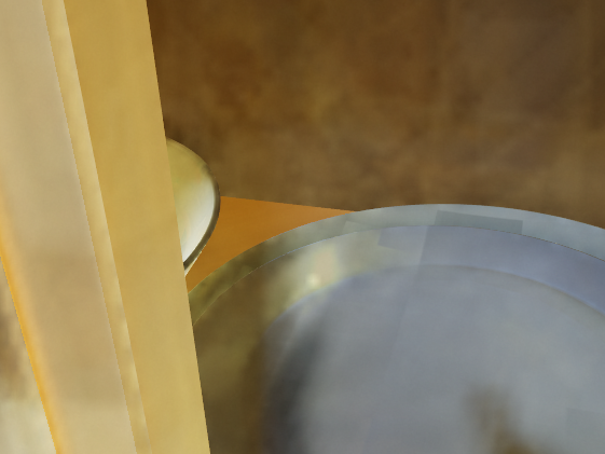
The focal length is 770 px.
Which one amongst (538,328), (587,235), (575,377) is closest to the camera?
(575,377)

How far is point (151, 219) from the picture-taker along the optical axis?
0.089 meters

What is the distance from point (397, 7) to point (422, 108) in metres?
0.059

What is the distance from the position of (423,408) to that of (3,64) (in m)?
0.242

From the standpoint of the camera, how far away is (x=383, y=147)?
1.493ft

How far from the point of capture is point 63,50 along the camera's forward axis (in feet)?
0.234

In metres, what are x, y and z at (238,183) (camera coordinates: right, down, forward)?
(-0.041, -0.028, 0.499)

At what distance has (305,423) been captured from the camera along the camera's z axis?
28.3 cm

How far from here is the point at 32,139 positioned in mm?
76

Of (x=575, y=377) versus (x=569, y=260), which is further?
(x=569, y=260)

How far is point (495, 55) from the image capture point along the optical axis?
40.8 cm

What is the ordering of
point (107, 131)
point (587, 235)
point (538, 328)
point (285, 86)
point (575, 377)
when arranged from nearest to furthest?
point (107, 131)
point (575, 377)
point (538, 328)
point (587, 235)
point (285, 86)

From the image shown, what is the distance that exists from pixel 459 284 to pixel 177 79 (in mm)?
224

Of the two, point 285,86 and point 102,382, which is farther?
point 285,86

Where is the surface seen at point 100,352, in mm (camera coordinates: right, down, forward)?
(-23, 14, 89)

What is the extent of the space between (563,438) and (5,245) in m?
0.237

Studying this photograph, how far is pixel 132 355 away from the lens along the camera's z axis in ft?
0.296

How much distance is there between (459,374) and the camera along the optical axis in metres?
0.302

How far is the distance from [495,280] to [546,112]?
0.115m

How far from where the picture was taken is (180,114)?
0.485 metres

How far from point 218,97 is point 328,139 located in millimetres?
72

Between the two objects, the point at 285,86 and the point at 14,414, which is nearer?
the point at 14,414

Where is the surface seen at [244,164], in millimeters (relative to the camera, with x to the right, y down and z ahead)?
(-37, -40, 490)
